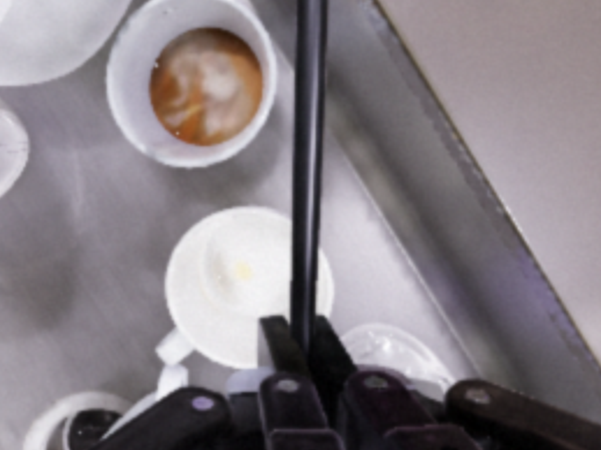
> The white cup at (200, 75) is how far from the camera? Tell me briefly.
The distance from the camera to the white cup at (200, 75) is 35.6 cm.
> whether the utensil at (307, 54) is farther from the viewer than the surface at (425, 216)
no
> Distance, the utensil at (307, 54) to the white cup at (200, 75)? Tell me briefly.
The distance separating the utensil at (307, 54) and the white cup at (200, 75) is roughly 23.3 cm.
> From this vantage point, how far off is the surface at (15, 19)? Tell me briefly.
The depth of the surface at (15, 19) is 24.0 cm.
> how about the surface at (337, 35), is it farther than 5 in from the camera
yes
